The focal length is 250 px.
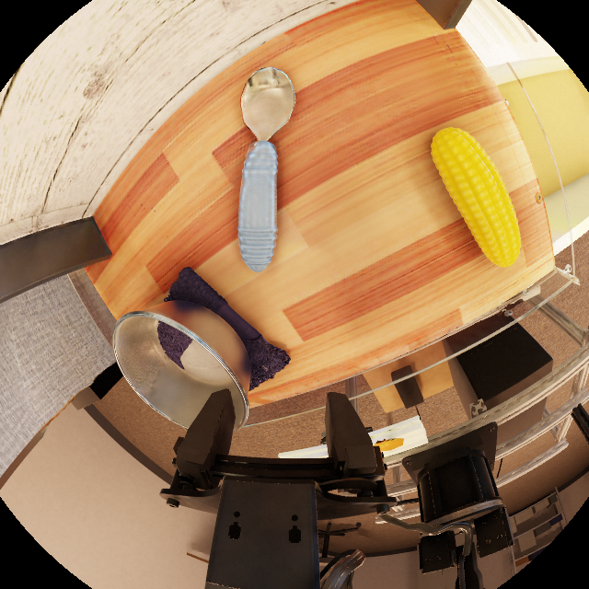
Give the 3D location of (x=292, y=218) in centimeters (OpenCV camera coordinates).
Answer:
(-0.1, -4.7, 14.6)

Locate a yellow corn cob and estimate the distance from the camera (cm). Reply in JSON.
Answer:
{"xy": [500, 227], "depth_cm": 9.6}

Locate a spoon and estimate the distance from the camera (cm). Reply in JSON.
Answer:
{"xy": [273, 106], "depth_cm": 11.7}

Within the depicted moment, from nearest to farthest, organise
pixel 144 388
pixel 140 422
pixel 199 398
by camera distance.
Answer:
pixel 144 388
pixel 199 398
pixel 140 422

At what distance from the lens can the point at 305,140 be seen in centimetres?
12.5

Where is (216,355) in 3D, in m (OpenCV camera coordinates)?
(-0.043, 0.034, 0.130)

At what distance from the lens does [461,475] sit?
162mm

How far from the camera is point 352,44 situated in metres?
0.092

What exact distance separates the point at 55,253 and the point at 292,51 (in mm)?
221

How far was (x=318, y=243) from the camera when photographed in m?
0.150

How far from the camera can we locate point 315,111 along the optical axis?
4.60 inches

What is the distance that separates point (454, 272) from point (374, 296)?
59 mm

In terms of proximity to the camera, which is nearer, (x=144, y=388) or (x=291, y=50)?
(x=291, y=50)

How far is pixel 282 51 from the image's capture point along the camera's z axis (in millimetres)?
101

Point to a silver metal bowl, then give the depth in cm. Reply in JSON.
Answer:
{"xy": [225, 351], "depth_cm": 14.2}

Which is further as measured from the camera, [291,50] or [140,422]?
[140,422]

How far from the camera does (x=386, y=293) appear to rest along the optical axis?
0.155 meters

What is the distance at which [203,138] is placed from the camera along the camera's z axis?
0.132m

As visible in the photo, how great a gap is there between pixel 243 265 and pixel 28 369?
23.8 cm

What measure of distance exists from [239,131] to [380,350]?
7.08 inches
